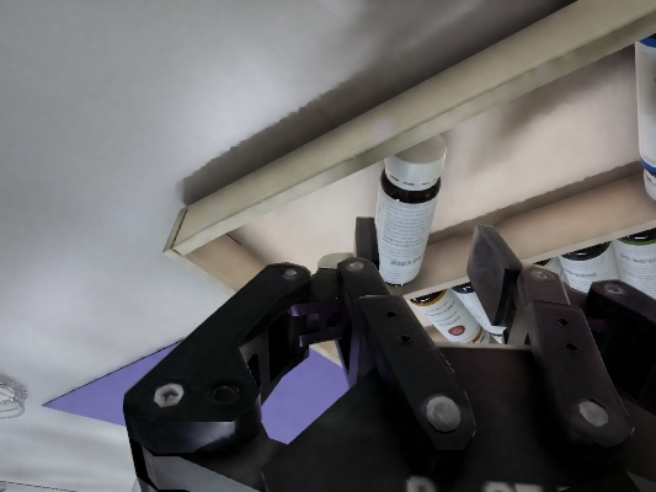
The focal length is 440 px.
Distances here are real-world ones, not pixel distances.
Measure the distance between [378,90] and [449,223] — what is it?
79 millimetres

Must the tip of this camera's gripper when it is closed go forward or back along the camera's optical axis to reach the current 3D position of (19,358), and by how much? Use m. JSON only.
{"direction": "forward", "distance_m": 0.198}

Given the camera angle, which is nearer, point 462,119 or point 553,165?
point 462,119

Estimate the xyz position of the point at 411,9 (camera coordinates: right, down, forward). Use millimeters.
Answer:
(26, -73, 134)

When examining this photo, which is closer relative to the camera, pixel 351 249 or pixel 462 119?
pixel 462 119

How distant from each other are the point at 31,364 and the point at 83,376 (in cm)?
4.0

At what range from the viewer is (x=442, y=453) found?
0.066m

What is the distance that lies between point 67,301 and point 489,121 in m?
0.274

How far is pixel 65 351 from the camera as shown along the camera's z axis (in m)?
0.352

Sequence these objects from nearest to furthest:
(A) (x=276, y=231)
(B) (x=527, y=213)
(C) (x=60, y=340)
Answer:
(B) (x=527, y=213) → (A) (x=276, y=231) → (C) (x=60, y=340)

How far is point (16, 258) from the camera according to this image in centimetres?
25.4

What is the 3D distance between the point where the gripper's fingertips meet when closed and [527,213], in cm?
6.5

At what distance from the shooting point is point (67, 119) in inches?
6.94

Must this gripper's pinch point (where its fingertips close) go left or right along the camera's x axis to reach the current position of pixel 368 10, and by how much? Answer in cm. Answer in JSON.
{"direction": "left", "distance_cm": 2.3}

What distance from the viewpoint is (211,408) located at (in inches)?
3.01

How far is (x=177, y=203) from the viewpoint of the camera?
8.29 inches

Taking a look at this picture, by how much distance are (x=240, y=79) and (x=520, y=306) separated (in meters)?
0.120

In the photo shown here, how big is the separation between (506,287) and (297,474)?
0.294 ft

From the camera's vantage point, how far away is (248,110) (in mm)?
167

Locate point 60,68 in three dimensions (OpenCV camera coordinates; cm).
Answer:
(-9.3, -6.2, 15.9)

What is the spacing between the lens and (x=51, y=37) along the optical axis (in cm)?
15.0

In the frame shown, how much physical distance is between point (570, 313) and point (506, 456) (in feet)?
0.139

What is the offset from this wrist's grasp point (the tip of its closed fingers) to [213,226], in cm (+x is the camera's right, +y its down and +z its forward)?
(-8.1, -0.6, 0.8)

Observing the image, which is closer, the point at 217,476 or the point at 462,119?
the point at 217,476

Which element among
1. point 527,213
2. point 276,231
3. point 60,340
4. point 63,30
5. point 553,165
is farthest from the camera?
point 60,340

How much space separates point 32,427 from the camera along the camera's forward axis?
0.529 metres

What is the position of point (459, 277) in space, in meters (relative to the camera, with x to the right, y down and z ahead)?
(0.061, 0.015, 0.200)
